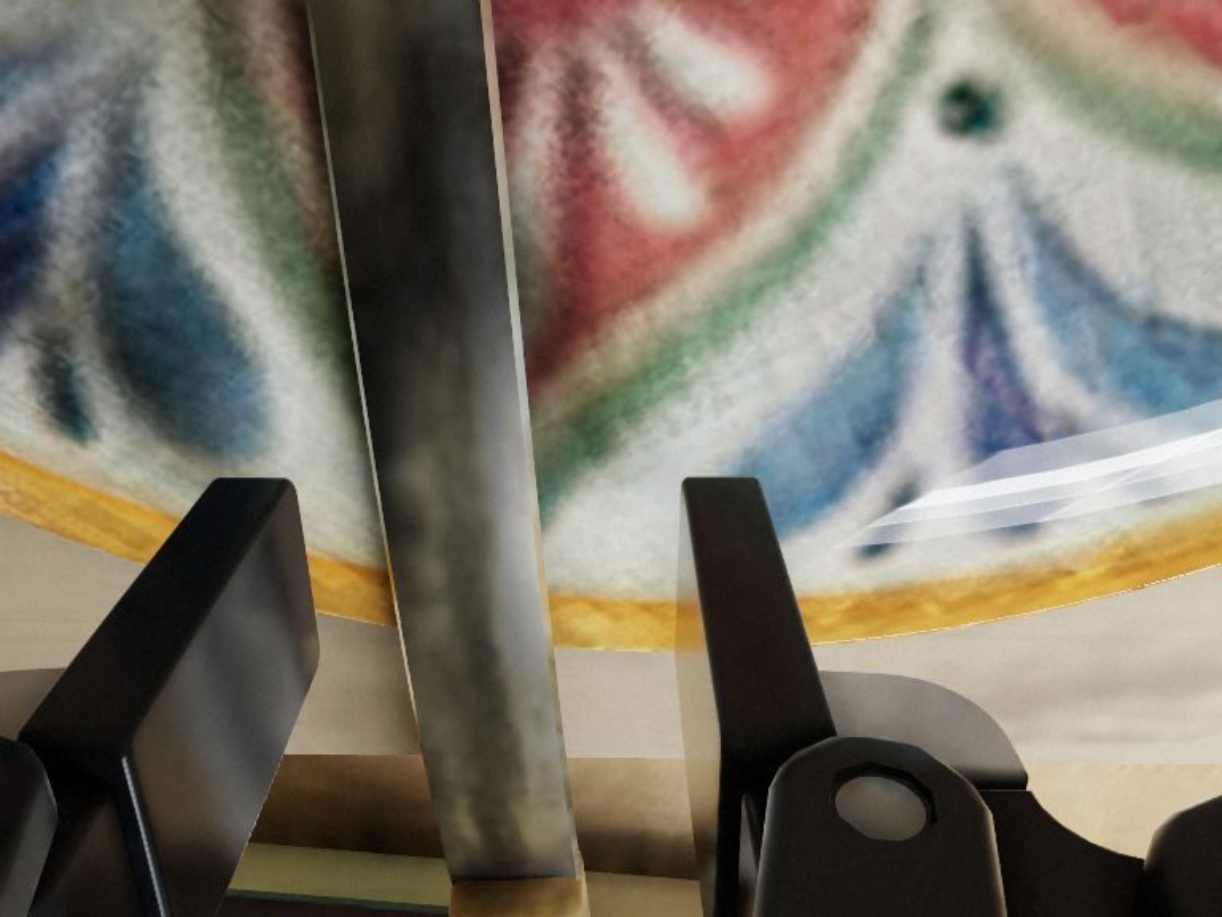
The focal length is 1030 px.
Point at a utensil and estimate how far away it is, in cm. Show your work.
Position in the image: (462, 293)
Opposite edges: (372, 466), (532, 449)
Apparent span = sqrt((532 - 372)^2 + (466 - 449)^2) = 161 px
Actual span ≈ 1.5 cm
Distance = focal length * actual span / apparent span = 1030 * 1.5 / 161 = 9.6 cm
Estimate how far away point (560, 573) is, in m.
0.118
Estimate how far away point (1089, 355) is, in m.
0.104
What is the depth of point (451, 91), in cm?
7.9
